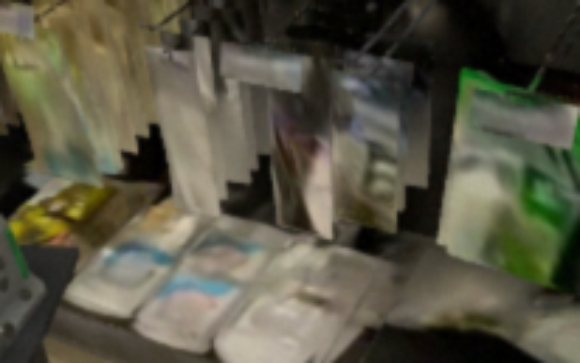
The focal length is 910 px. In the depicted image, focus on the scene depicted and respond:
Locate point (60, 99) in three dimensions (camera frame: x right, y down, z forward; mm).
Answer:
(-312, -111, 1215)

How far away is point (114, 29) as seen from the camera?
1277 mm

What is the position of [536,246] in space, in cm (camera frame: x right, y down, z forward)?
(27.0, 7.2, 102.1)

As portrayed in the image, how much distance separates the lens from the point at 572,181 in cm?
96.0

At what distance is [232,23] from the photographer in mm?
1151

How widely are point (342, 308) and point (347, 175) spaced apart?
0.342m

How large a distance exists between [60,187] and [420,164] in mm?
732

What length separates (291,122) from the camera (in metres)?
1.085

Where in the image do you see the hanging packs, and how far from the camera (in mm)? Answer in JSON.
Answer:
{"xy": [387, 147], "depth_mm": 1030}

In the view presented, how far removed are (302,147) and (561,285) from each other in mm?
335

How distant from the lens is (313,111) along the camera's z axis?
106.2 cm

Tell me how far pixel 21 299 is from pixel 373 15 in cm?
54.2

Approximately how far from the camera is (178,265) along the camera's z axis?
149.5 centimetres

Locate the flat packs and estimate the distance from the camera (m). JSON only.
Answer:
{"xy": [299, 313], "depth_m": 1.351}

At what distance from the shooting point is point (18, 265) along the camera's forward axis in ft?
3.020

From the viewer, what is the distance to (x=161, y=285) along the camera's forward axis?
145.8 centimetres
